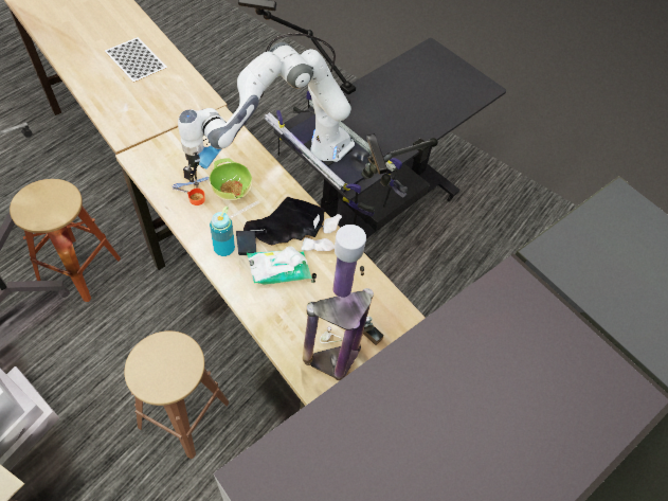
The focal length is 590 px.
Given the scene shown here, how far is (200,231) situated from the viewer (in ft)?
8.430

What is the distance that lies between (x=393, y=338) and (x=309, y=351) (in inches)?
15.07

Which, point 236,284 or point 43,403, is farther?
point 43,403

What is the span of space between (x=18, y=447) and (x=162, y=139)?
1.614 m

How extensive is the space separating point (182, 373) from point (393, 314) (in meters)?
0.937

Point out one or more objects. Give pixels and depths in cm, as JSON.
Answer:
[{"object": "purple stand", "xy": [351, 310], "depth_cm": 190.9}, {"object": "black cloth", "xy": [306, 215], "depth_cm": 263.1}, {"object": "black wallet", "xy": [246, 239], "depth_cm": 253.1}, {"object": "lime green bowl", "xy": [216, 181], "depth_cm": 269.4}, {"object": "blue water bottle", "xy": [219, 238], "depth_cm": 239.2}]

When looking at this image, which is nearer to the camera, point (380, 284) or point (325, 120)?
point (380, 284)

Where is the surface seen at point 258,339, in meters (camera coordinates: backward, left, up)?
(-2.304, 0.292, -0.346)

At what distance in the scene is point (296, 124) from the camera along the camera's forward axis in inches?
120.72

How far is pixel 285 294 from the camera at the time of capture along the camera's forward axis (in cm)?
242.4

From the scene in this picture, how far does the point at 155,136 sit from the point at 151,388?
1.198 meters

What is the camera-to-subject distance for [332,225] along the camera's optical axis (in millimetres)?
2615

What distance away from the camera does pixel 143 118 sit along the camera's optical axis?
2923 mm

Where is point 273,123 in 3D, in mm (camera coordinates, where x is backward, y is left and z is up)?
(-3006, 306, 644)

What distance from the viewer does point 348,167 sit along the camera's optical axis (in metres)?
2.890

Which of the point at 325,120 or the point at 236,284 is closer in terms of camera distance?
the point at 236,284

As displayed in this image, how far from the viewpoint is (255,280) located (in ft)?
7.902

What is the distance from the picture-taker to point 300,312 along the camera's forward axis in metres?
2.382
